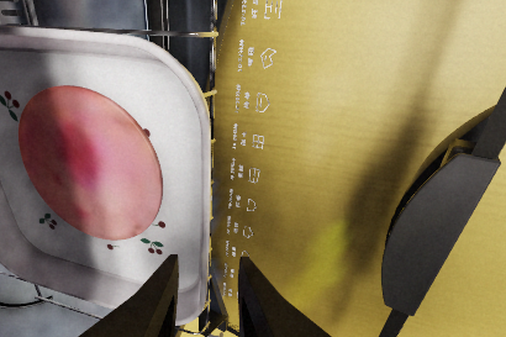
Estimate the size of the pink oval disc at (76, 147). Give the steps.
Actual size ≈ 8.1 cm
Opposite edges: (29, 100), (151, 222)
Apparent size = √((151 - 29)² + (222 - 100)²) = 173 px
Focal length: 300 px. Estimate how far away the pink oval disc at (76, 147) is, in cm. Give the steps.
Distance = focal length × actual size / apparent size = 300 × 8.1 / 173 = 14.0 cm
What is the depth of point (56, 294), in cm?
26.3
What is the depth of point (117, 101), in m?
0.133
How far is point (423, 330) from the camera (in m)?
0.234
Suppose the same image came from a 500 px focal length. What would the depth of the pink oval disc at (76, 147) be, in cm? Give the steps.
Distance = focal length × actual size / apparent size = 500 × 8.1 / 173 = 23.4 cm
